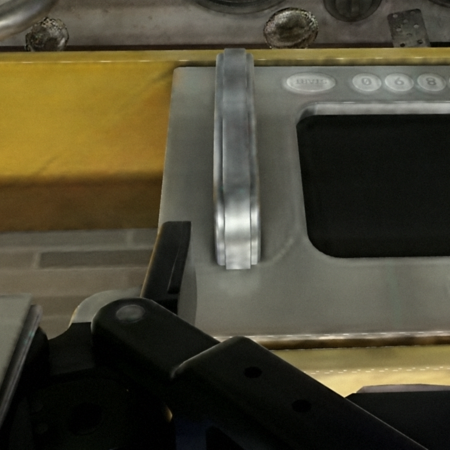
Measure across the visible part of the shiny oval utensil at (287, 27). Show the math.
Physical span: about 4.4 cm
Endpoints: (263, 28), (318, 27)
Span in the image = sqrt((318 - 263)^2 + (28 - 27)^2) = 55 px
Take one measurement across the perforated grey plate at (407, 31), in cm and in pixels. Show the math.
Physical span: about 2.8 cm
Endpoints: (391, 35), (425, 27)
Span in the image = sqrt((425 - 391)^2 + (35 - 27)^2) = 35 px
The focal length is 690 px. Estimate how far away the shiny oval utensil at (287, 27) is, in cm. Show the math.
Depth = focal length * physical span / span in the image = 690 * 4.4 / 55 = 55.2 cm
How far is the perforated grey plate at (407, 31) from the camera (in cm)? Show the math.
Depth = focal length * physical span / span in the image = 690 * 2.8 / 35 = 55.2 cm
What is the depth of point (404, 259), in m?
0.27
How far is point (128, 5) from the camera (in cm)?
61.0
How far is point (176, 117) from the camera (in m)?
0.32
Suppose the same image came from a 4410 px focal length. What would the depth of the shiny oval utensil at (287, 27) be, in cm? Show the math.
Depth = focal length * physical span / span in the image = 4410 * 4.4 / 55 = 352.8 cm
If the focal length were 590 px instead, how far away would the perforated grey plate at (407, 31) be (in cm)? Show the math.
Depth = focal length * physical span / span in the image = 590 * 2.8 / 35 = 47.2 cm
